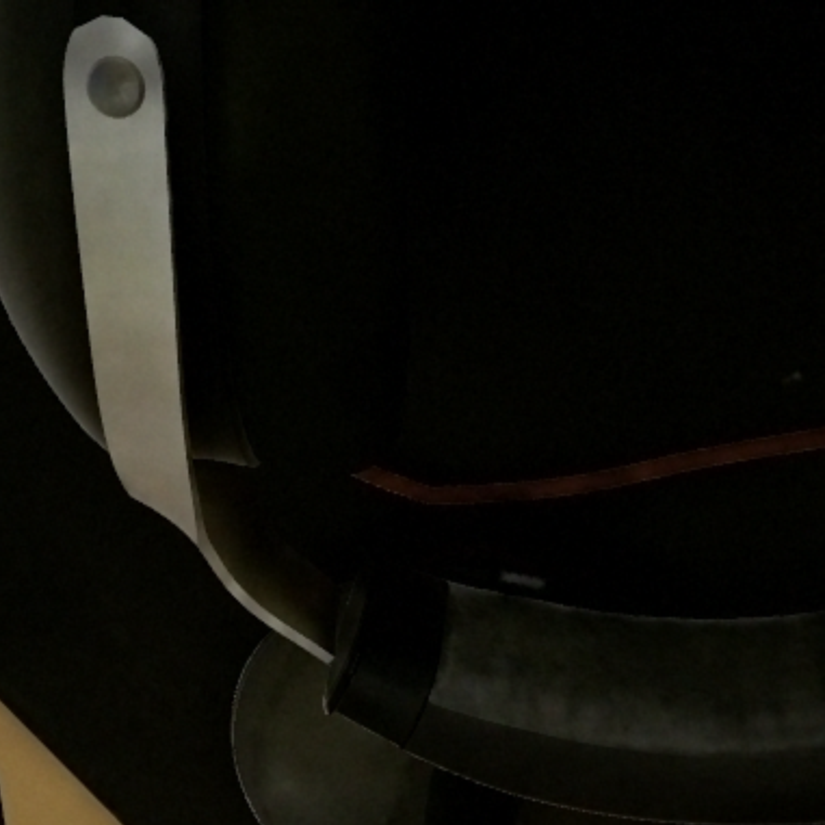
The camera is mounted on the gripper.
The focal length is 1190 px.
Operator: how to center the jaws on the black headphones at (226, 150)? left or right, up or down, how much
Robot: To point right at the black headphones, I need to shift 1.0 inches left and 2.3 inches up.
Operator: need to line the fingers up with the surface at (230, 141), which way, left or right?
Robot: Compared with the jaws, the surface at (230, 141) is off to the left.
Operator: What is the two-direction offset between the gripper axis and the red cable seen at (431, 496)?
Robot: In the tool frame, pointing the fingers straight at the red cable seen at (431, 496) calls for a shift of 0.2 inches left and 0.6 inches down.
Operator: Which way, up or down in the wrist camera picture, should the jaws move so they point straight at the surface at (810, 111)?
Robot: To point straight at the surface at (810, 111), the robot's hand shifts in its camera picture up.
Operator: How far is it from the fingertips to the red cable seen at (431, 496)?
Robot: The red cable seen at (431, 496) is located 5.6 inches from the end effector's fingertips.
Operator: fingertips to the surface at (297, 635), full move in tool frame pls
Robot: In the gripper's own frame, the offset from the fingertips to the surface at (297, 635) is 1.1 inches left, 0.9 inches down and 3.4 inches forward.
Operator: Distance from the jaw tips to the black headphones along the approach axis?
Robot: In the gripper's forward direction, the gap from the tips to the black headphones measures 1.3 inches.
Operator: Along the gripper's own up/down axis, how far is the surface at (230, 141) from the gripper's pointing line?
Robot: In the end effector frame, the vertical misalignment between the approach axis and the surface at (230, 141) is 2.3 inches up.
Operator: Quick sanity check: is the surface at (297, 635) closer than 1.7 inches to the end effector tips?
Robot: No
